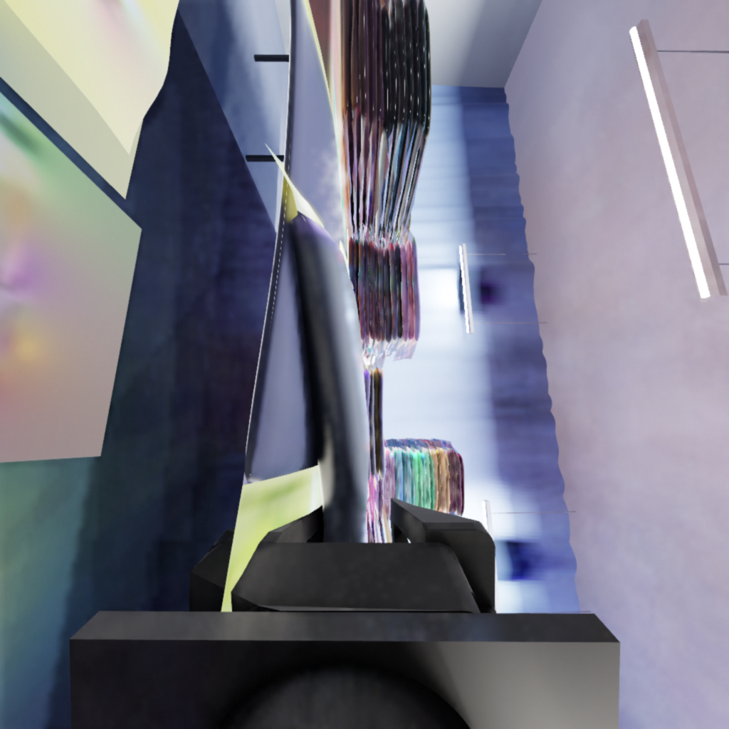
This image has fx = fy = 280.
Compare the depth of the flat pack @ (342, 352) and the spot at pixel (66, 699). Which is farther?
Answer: spot at pixel (66, 699)
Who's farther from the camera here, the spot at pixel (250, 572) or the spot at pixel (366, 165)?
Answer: spot at pixel (366, 165)
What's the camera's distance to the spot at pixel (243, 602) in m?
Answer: 0.066
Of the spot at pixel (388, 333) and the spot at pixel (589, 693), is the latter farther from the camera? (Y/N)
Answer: N
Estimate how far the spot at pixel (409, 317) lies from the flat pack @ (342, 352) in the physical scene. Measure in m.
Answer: 0.547
